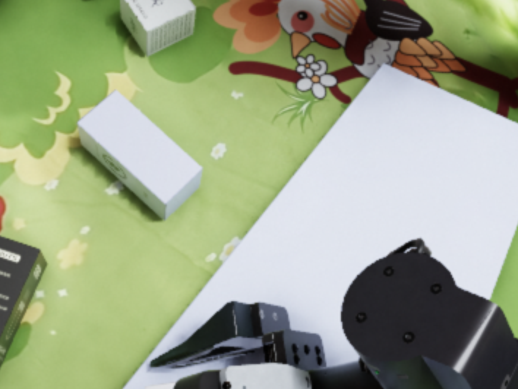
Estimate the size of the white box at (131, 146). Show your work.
True size ≈ 8.9 cm
Edge pixels: (91, 109), (188, 198)
Apparent size = √((188 − 91)² + (198 − 109)²) = 132 px
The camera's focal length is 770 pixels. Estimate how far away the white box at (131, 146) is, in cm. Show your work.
Depth = focal length × true size ÷ apparent size = 770 × 8.9 ÷ 132 = 51.9 cm
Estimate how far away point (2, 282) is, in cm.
46.3
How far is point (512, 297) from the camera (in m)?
0.568
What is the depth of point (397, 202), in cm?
56.6
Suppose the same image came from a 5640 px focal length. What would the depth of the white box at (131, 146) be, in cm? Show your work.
Depth = focal length × true size ÷ apparent size = 5640 × 8.9 ÷ 132 = 380.3 cm
